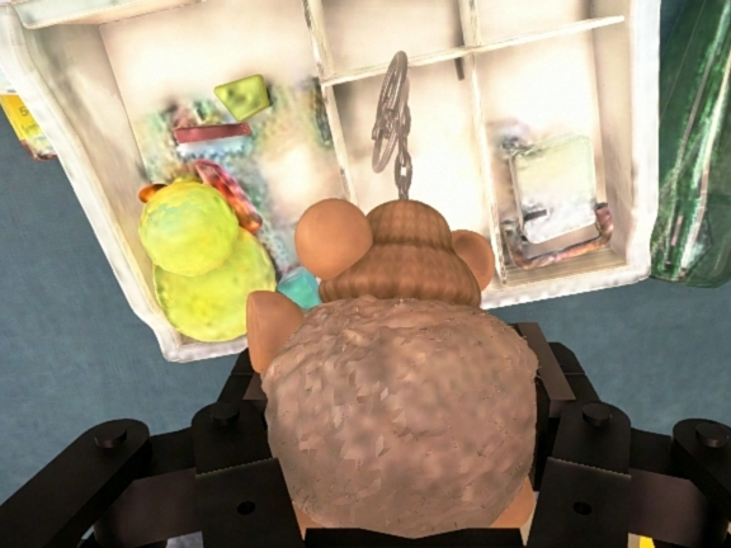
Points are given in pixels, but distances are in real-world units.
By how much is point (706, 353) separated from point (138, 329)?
47.2cm

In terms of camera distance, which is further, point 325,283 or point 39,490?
point 325,283

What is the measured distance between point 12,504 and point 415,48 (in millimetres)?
218

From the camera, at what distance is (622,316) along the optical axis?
500mm

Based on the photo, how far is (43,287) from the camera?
517 millimetres

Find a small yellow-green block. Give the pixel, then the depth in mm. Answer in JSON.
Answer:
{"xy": [243, 104], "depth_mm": 262}

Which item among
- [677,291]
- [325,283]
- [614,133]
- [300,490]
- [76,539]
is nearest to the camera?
[76,539]

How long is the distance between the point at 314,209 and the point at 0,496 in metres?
0.61

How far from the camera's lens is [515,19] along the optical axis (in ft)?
0.82

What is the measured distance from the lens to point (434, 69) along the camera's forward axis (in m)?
0.26

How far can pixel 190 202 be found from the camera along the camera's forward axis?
0.23m

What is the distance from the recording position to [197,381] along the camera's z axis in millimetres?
543

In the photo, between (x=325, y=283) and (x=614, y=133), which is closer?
(x=325, y=283)

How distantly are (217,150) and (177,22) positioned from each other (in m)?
0.05

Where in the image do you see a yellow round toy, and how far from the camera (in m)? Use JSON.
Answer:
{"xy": [217, 265], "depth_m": 0.249}

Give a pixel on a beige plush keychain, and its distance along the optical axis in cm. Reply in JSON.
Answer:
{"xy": [416, 428], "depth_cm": 10.8}

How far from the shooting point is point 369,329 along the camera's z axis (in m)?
0.12

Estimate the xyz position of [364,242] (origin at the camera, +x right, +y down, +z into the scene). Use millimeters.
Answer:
(0, -7, 136)

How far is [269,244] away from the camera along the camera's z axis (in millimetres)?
289

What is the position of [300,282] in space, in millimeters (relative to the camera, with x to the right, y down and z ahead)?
(-29, 4, 281)
